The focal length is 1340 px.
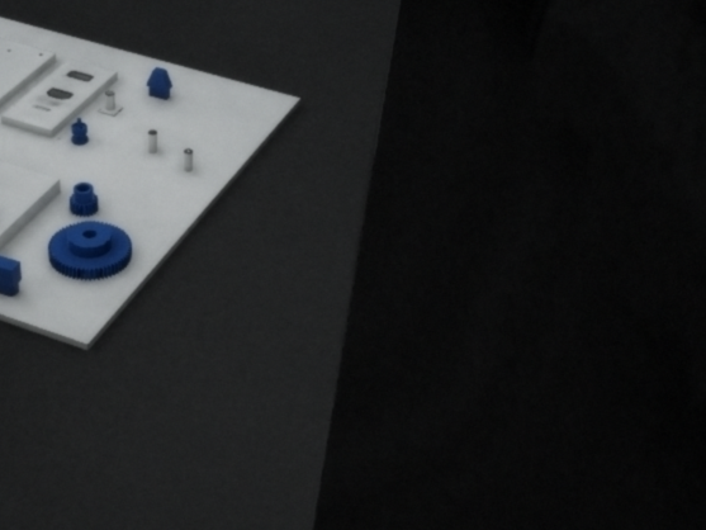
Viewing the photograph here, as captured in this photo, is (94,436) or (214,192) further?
(214,192)

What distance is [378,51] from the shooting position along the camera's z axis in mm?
1313

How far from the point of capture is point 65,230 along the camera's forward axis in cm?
100.9

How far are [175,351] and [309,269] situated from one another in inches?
5.54

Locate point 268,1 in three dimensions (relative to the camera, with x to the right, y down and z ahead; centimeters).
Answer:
(-8.8, -27.1, 137.8)

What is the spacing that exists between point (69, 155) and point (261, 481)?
15.45 inches

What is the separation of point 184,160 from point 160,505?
0.365m

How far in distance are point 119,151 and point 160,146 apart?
0.115 feet

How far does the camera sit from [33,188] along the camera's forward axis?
1043mm

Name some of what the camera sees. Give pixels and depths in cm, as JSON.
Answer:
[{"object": "large blue gear", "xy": [93, 260], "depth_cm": 98.2}]

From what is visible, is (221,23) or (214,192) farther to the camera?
(221,23)

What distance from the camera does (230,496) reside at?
83.2cm

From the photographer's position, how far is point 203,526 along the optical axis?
0.811m

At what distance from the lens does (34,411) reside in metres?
0.875

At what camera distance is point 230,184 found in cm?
110.5

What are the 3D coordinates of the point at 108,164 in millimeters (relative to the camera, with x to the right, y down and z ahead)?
(-203, -84, 1104)

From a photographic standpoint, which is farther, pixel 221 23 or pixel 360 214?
pixel 221 23

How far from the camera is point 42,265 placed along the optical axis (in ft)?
3.242
